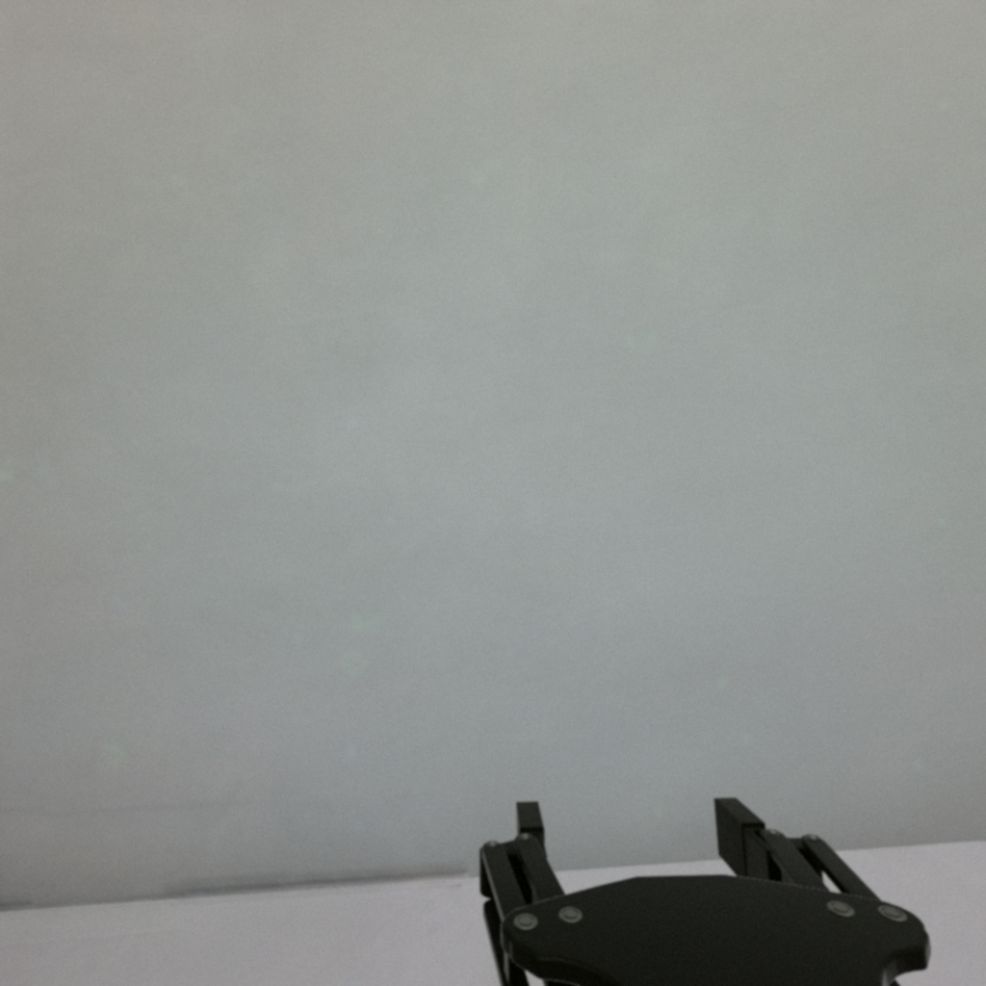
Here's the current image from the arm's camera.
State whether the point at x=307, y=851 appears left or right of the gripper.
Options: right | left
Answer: left
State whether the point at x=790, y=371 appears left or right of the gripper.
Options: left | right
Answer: right
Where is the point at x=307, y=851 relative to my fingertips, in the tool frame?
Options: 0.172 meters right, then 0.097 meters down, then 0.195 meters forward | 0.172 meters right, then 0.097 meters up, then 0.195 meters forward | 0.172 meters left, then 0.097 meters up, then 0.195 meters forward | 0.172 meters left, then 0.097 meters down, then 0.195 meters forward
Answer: 0.172 meters left, then 0.097 meters down, then 0.195 meters forward
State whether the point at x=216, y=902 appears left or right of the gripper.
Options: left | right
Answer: left
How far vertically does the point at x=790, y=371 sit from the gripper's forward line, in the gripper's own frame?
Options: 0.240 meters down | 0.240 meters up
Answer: 0.240 meters up
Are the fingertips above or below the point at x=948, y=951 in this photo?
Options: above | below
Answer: above
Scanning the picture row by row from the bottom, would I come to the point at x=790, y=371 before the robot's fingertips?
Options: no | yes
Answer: no
